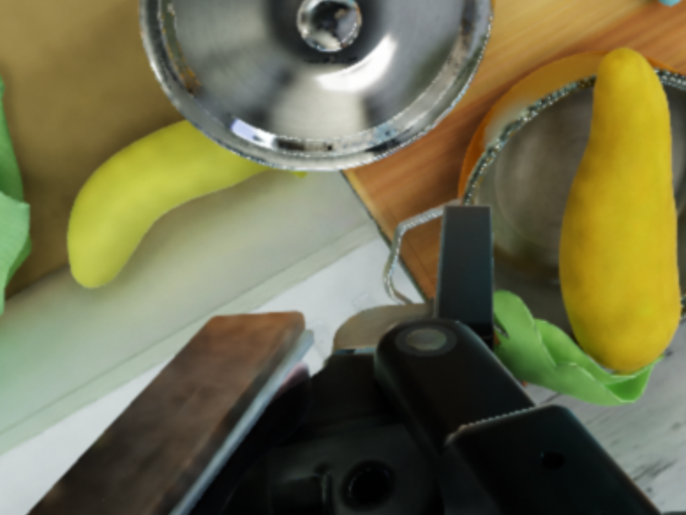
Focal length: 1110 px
Which is nearer the fingertip pads, the yellow banana seen at (x=150, y=189) or the silver pot lid seen at (x=339, y=9)?
Answer: silver pot lid
Which is nearer the fingertip pads, the spot at pixel (x=219, y=272) or the yellow squash seen at (x=607, y=208)?
Answer: yellow squash seen at (x=607, y=208)
In the wrist image, what vertical offset does the spot at pixel (x=589, y=410) have from the end effector's pointing axis (cm)? Number only. Count down as positive.
Answer: 14.0
